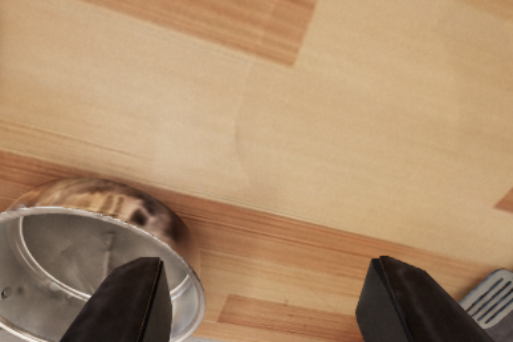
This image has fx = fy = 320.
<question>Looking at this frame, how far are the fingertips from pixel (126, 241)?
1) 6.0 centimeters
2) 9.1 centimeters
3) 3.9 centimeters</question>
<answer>2) 9.1 centimeters</answer>
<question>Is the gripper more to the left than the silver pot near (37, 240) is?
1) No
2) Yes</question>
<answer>1) No</answer>
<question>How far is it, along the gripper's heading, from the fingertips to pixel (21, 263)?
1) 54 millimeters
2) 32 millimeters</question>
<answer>1) 54 millimeters</answer>
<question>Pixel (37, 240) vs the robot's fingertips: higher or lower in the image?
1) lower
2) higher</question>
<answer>2) higher</answer>
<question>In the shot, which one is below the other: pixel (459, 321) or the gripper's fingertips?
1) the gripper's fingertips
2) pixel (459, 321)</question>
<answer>2) pixel (459, 321)</answer>
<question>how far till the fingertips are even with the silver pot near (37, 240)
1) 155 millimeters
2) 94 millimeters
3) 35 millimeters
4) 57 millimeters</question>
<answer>4) 57 millimeters</answer>
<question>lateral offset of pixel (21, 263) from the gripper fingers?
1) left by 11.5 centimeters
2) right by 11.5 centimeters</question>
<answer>1) left by 11.5 centimeters</answer>
